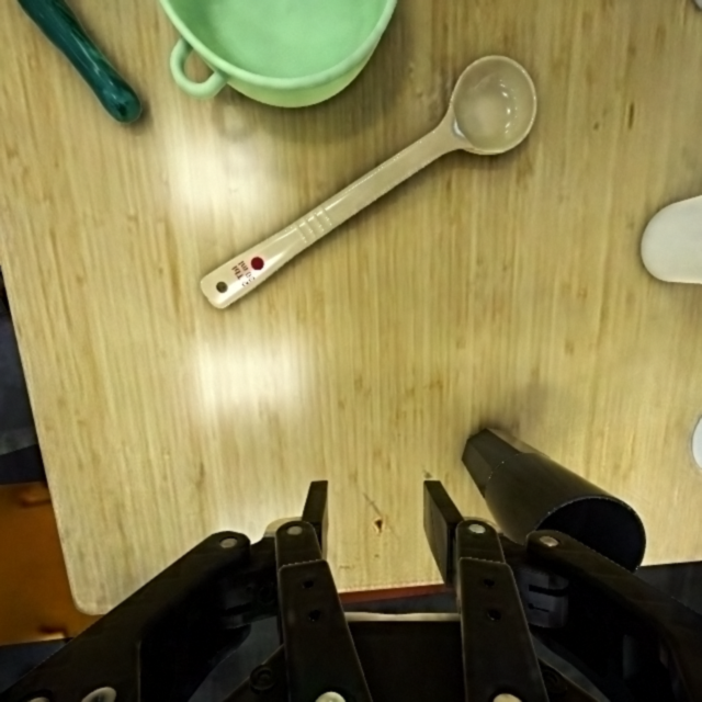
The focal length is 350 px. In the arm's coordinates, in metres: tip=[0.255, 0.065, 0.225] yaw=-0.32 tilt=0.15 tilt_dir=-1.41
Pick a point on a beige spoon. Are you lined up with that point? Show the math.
Beige spoon: pixel (490, 121)
Where the gripper would land: (349, 387)
Error right in the image ≈ 0.113 m
Error up in the image ≈ 0.219 m
Image right, in the arm's axes = (cos(yaw), sin(yaw)) = (cos(-0.32), sin(-0.32)) = (0.949, -0.315)
Image up, in the arm's axes = (-sin(yaw), cos(yaw)) = (0.315, 0.949)
Move = error right × image right + error up × image up = 0.113 × (0.949, -0.315) + 0.219 × (0.315, 0.949) = (0.176, 0.172) m
New position = tip + move = (0.255, 0.065) + (0.176, 0.172) = (0.431, 0.237) m
Length of the move = √(0.176² + 0.172²) = 0.246 m
Lined up (within 0.02 m)? 0.246 ≥ 0.02, so no
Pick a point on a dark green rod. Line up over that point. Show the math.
Dark green rod: pixel (123, 95)
Where the gripper would land: (349, 387)
Error right in the image ≈ -0.159 m
Error up in the image ≈ 0.218 m
Image right, in the arm's axes = (cos(yaw), sin(yaw)) = (cos(-0.32), sin(-0.32)) = (0.949, -0.315)
Image up, in the arm's axes = (-sin(yaw), cos(yaw)) = (0.315, 0.949)
Move = error right × image right + error up × image up = -0.159 × (0.949, -0.315) + 0.218 × (0.315, 0.949) = (-0.082, 0.257) m
New position = tip + move = (0.255, 0.065) + (-0.082, 0.257) = (0.173, 0.322) m
Length of the move = √((-0.082)² + 0.257²) = 0.270 m
Lined up before the move (within 0.02 m)? 0.270 ≥ 0.02, so no
